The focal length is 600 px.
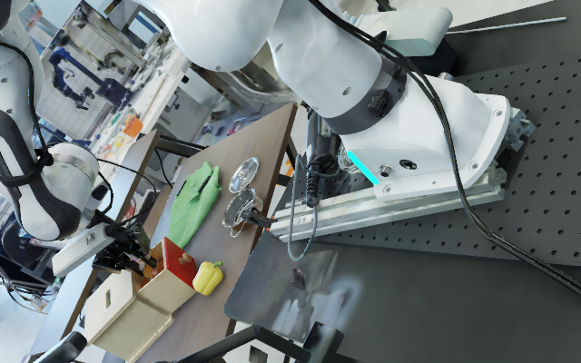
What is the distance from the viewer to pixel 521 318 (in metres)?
0.65

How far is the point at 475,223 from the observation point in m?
0.67

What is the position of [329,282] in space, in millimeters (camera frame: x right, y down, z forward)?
(59, 151, 903)

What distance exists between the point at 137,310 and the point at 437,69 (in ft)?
2.44

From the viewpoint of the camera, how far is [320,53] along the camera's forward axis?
71.2cm

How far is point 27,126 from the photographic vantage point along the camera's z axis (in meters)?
0.90

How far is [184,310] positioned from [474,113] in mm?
753

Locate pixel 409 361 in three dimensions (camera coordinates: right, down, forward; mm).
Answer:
(142, 214, 718)

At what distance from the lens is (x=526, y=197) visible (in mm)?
718

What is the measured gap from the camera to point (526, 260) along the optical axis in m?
0.63

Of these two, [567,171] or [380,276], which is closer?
[567,171]

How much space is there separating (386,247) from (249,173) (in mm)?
588

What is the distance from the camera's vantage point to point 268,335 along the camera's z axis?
783 millimetres

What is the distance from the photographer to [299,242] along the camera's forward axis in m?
1.02

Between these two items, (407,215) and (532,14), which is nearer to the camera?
(407,215)

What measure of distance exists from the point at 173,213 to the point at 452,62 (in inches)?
33.31

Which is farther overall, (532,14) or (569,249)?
(532,14)
